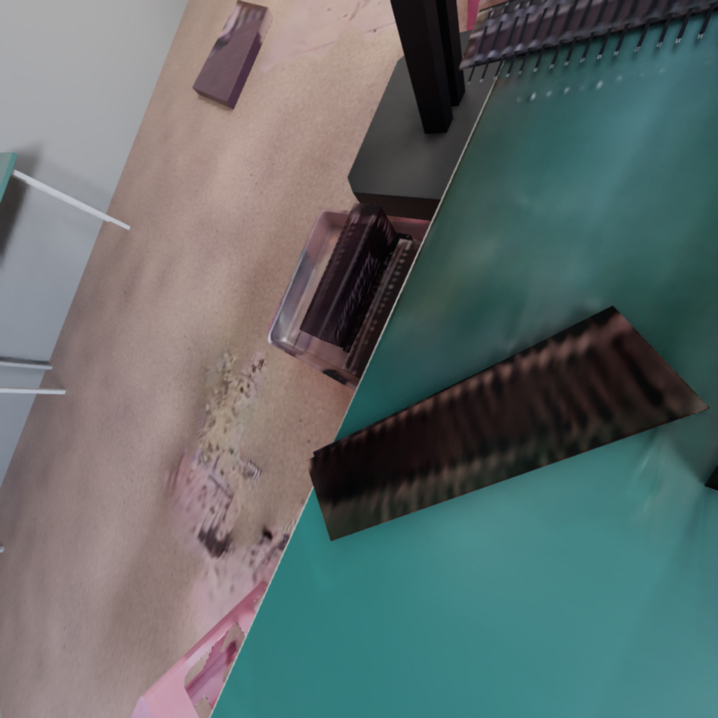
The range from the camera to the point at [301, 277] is 71 centimetres.
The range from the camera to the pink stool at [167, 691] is 80 centimetres.
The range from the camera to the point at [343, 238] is 50 centimetres.
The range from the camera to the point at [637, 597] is 17 centimetres.
